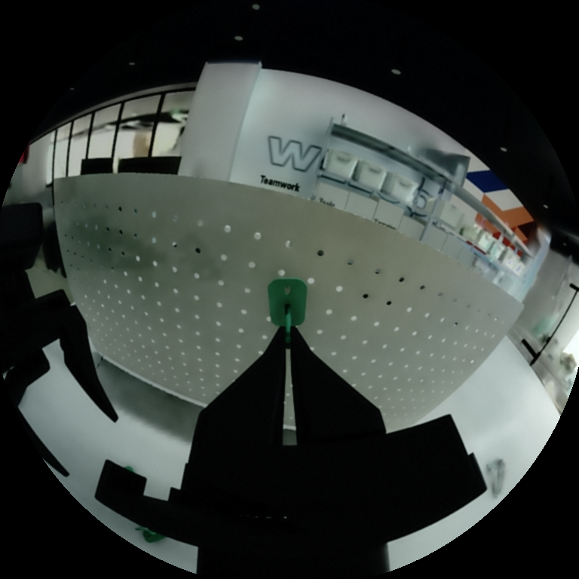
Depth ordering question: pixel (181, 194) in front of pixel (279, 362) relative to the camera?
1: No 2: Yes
1: No

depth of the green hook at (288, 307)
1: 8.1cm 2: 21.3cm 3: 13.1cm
3: 13.1cm

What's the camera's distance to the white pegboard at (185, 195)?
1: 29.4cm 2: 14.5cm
2: 14.5cm

